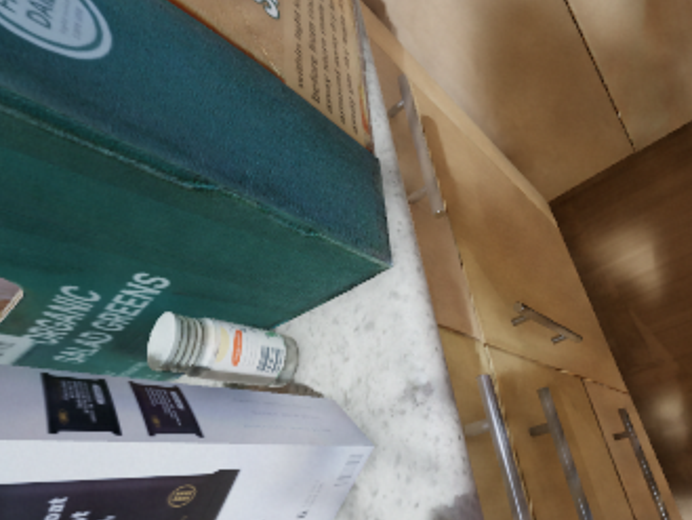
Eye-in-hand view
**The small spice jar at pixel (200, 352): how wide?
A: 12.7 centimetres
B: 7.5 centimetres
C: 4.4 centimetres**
C

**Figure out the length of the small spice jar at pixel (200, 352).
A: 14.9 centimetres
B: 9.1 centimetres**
B

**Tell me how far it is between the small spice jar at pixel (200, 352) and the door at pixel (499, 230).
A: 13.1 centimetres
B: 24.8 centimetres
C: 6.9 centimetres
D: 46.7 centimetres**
D

